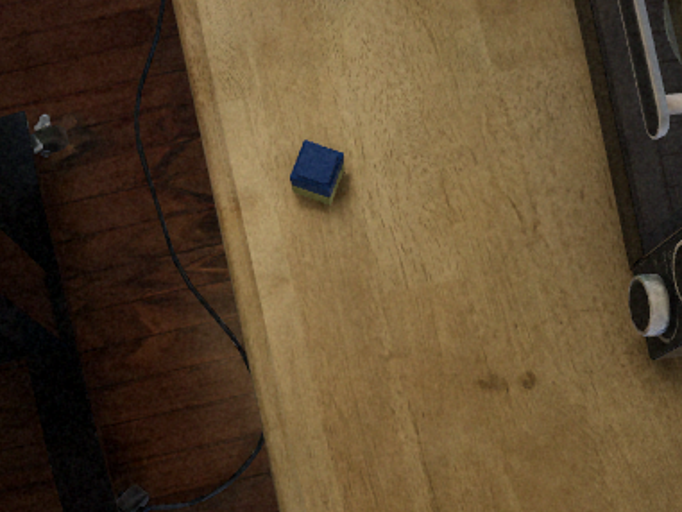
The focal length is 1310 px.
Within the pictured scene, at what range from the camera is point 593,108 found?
1031 millimetres

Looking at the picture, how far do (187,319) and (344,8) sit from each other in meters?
0.945

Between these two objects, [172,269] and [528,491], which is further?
[172,269]

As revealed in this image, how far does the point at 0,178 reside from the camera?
1.838 meters

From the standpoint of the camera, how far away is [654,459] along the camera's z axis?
0.966 metres

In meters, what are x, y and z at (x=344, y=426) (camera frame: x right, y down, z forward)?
(0.003, 0.127, 0.976)

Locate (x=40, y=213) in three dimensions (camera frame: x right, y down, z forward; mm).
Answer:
(-419, -59, 1818)

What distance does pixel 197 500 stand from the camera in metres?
1.856

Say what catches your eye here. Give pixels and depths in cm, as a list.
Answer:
- blue block (310, 169): 97.9 cm

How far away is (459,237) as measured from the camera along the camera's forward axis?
3.309ft

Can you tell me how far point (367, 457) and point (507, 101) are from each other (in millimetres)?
299

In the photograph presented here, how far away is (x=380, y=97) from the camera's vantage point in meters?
1.037

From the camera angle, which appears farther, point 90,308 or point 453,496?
point 90,308

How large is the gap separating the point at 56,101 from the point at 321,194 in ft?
3.660

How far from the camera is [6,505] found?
186.9cm

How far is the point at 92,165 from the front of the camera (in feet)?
6.509

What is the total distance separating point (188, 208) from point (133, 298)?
0.158 m
